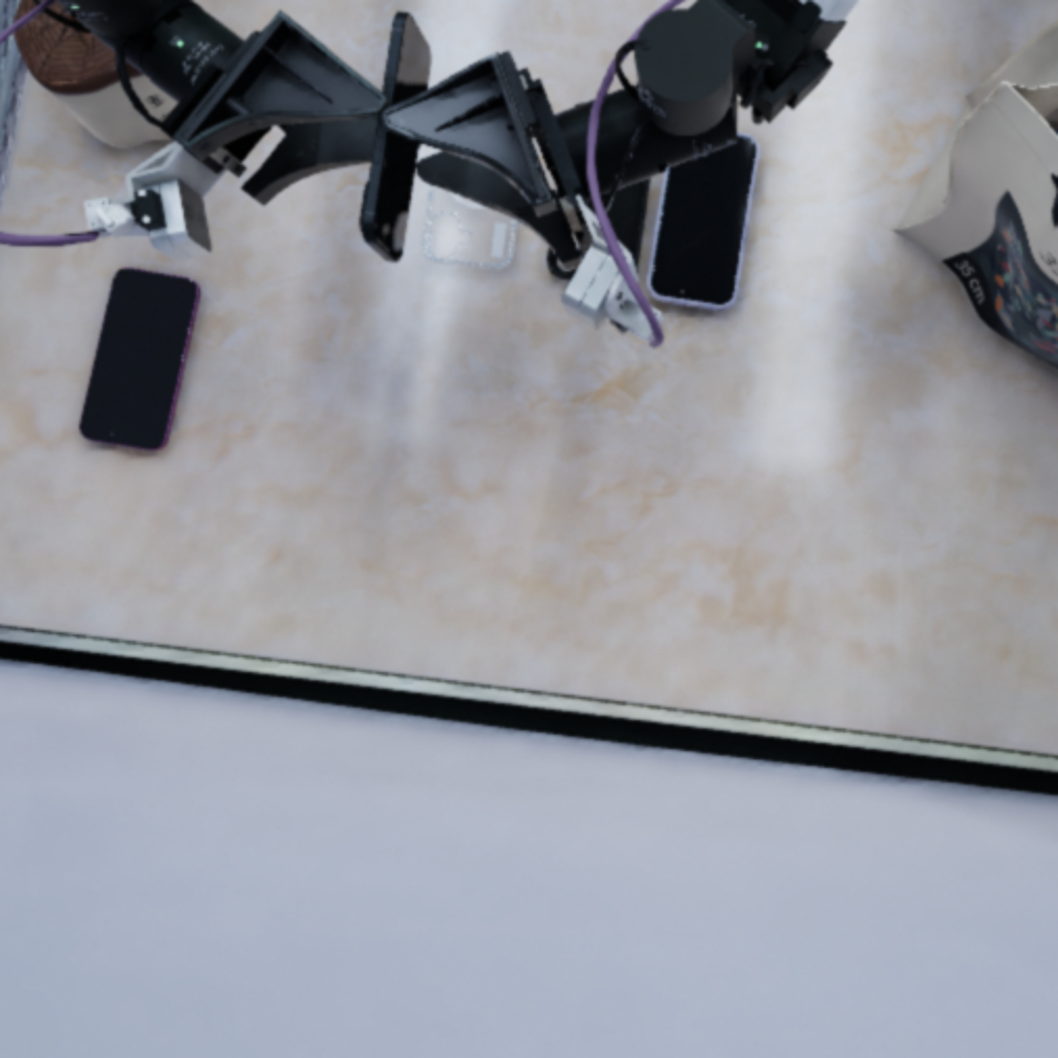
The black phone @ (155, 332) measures 7 cm across.
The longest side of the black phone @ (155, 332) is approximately 15 cm.
